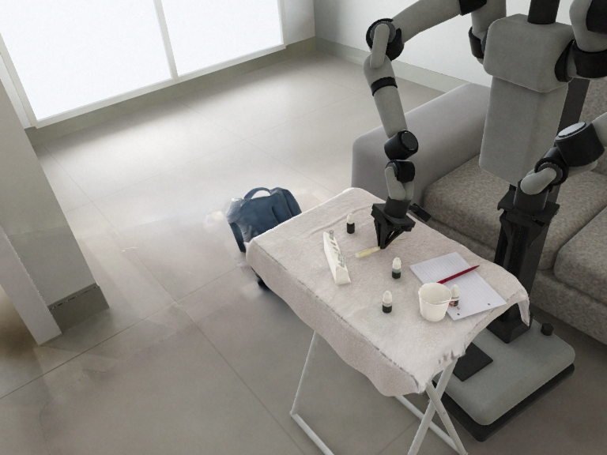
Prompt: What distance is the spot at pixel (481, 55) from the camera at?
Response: around 1.310 m

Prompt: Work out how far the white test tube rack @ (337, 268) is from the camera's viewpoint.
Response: around 1.184 m

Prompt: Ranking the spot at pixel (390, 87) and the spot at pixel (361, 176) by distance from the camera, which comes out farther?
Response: the spot at pixel (361, 176)

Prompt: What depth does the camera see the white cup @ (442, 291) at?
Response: around 1.111 m

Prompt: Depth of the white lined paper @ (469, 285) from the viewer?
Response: around 1.178 m

